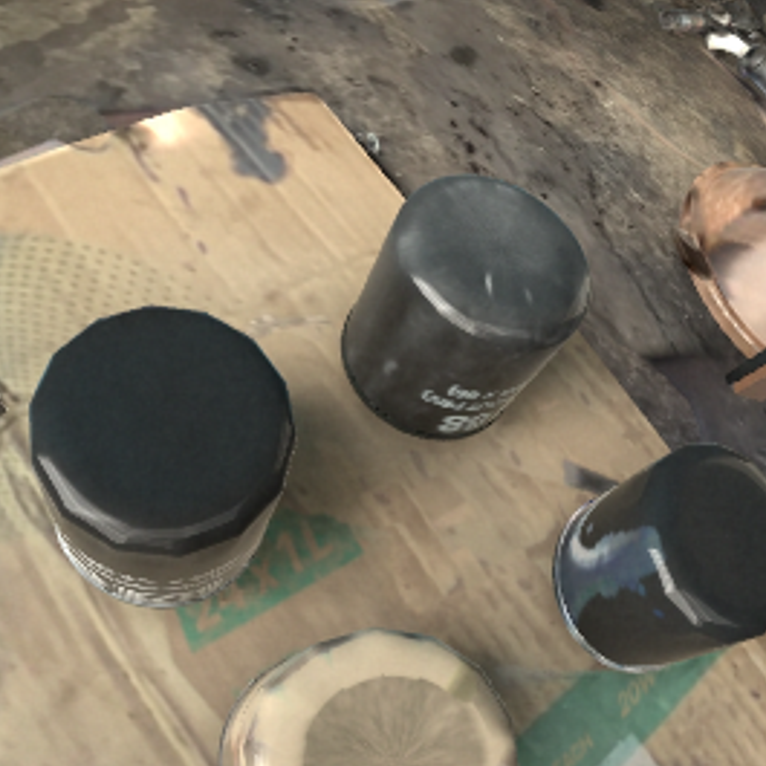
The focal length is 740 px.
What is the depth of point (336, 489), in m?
0.241
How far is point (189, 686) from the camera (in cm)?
19.9
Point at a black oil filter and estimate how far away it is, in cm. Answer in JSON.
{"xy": [432, 325], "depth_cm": 20.7}
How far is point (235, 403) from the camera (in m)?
0.173
